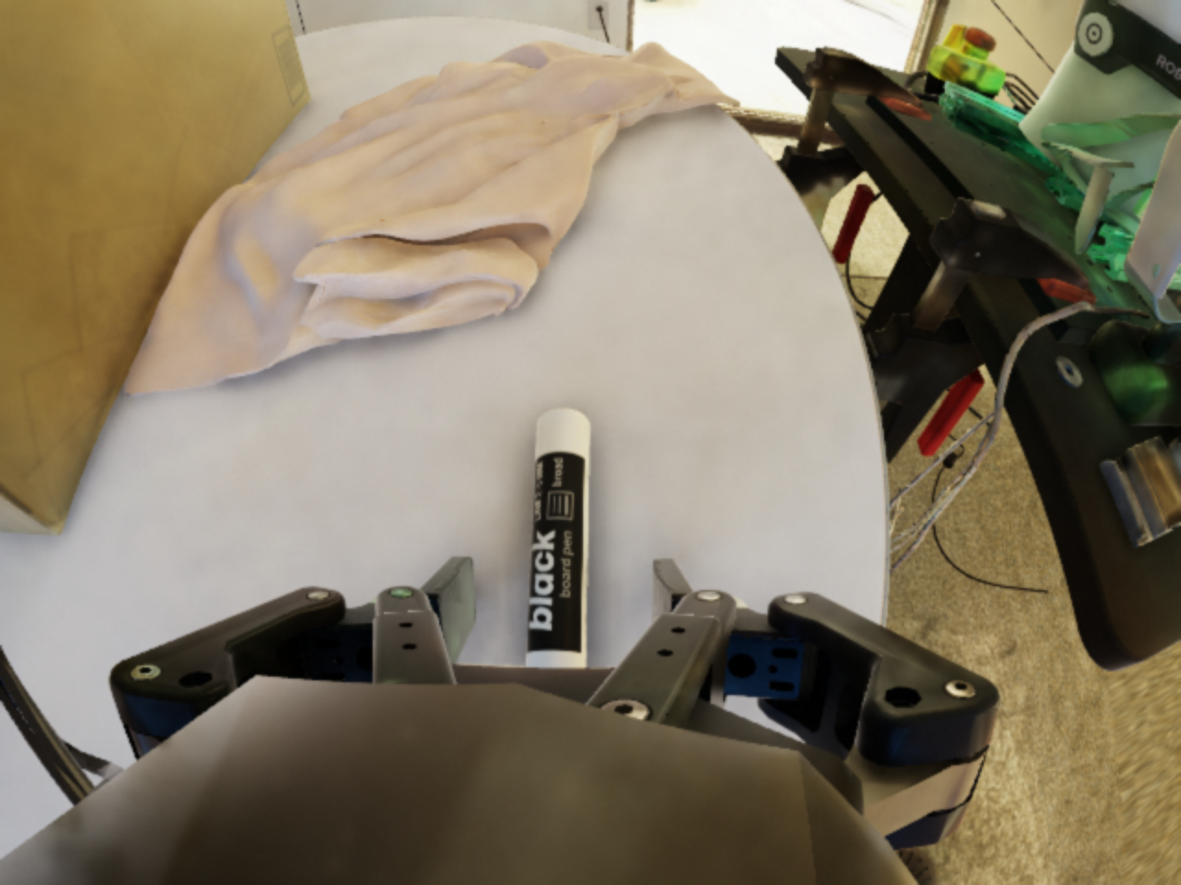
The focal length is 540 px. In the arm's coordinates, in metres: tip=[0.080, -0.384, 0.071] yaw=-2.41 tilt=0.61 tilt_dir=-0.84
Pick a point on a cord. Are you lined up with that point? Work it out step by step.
Cord: pixel (1028, 329)
Where the gripper would land, going straight down: (563, 593)
Offset right in the image ≈ 0.209 m
Offset up in the image ≈ 0.094 m
Image right, in the arm's axes = (cos(yaw), sin(yaw)) = (cos(-2.41), sin(-2.41)) = (-0.744, -0.668)
Image up, in the arm's axes = (-sin(yaw), cos(yaw)) = (0.668, -0.744)
Move = offset right · image right + offset up · image up = 0.209 · (-0.744, -0.668) + 0.094 · (0.668, -0.744) = (-0.093, -0.210) m
Target = tip + move = (0.080, -0.384) + (-0.093, -0.210) = (-0.013, -0.594) m
Length of the move = √((-0.093)² + (-0.210)²) = 0.230 m
Lined up (within 0.02 m)? 0.230 ≥ 0.02, so no
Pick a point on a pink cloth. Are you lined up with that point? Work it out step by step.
Pink cloth: pixel (344, 209)
Where the gripper would land, going straight down: (563, 593)
Offset right in the image ≈ -0.128 m
Offset up in the image ≈ 0.200 m
Image right, in the arm's axes = (cos(yaw), sin(yaw)) = (cos(-2.41), sin(-2.41)) = (-0.744, -0.668)
Image up, in the arm's axes = (-sin(yaw), cos(yaw)) = (0.668, -0.744)
Move = offset right · image right + offset up · image up = -0.128 · (-0.744, -0.668) + 0.200 · (0.668, -0.744) = (0.229, -0.063) m
Target = tip + move = (0.080, -0.384) + (0.229, -0.063) = (0.309, -0.447) m
Length of the move = √(0.229² + (-0.063)²) = 0.238 m
Lined up (within 0.02 m)? 0.238 ≥ 0.02, so no
